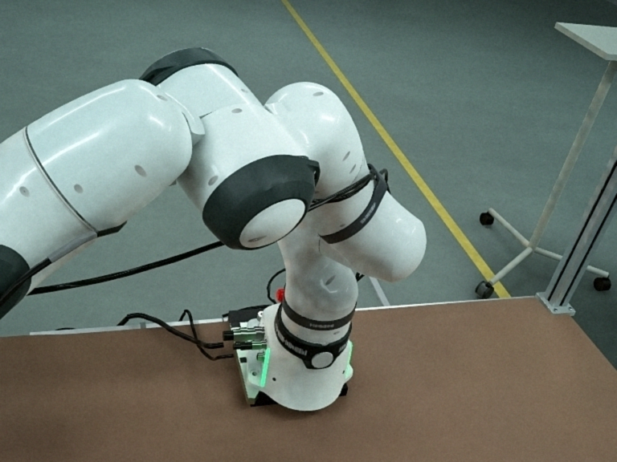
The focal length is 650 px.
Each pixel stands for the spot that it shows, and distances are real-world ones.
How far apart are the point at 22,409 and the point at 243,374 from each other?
13.78 inches

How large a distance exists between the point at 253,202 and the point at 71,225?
0.485 feet

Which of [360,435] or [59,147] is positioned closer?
[59,147]

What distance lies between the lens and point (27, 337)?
3.721ft

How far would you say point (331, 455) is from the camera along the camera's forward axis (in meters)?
1.04

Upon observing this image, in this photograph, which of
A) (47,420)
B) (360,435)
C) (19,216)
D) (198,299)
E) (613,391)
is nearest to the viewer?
(19,216)

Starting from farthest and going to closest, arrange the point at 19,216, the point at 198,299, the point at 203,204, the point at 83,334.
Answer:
the point at 198,299 > the point at 83,334 > the point at 203,204 > the point at 19,216

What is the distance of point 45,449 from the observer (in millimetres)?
970

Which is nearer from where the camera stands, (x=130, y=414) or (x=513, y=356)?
(x=130, y=414)

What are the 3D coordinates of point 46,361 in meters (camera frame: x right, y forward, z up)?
(-0.443, 1.104, -0.221)

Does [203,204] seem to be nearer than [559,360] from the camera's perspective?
Yes

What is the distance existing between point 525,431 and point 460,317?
291 mm

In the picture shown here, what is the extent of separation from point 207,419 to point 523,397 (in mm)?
584

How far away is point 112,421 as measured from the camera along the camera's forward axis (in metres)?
1.03

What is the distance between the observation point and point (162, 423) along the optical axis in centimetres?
104.0

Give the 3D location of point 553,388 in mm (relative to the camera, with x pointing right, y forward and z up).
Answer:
(467, 1246, -301)

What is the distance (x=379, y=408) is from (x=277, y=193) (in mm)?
686

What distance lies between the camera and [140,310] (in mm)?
2287

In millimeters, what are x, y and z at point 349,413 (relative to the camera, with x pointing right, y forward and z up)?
(69, 1118, -313)

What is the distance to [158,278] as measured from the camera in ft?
8.00

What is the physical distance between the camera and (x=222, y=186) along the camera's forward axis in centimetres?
56.2

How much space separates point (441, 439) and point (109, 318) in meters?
1.45

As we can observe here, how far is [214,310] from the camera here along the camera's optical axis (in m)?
2.35
